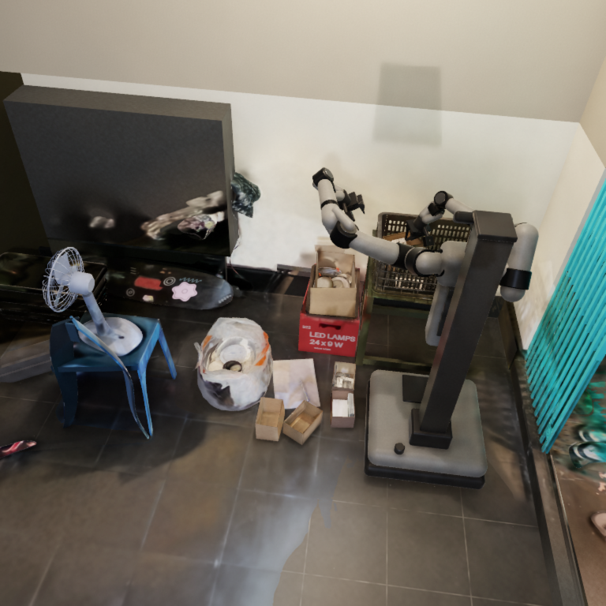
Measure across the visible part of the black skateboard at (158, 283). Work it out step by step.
Physical span ≈ 21.8 cm
Opposite edges: (155, 303), (162, 264)
Span in the image = sqrt((162 - 155)^2 + (303 - 264)^2) = 40 px
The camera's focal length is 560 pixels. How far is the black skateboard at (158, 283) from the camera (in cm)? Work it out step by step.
Depth = focal length * physical span / span in the image = 560 * 21.8 / 40 = 305.2 cm
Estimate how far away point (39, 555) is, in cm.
206.9
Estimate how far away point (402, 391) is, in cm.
246.7
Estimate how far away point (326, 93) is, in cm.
241.5
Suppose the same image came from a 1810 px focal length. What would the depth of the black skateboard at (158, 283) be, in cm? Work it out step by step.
Depth = focal length * physical span / span in the image = 1810 * 21.8 / 40 = 986.5 cm
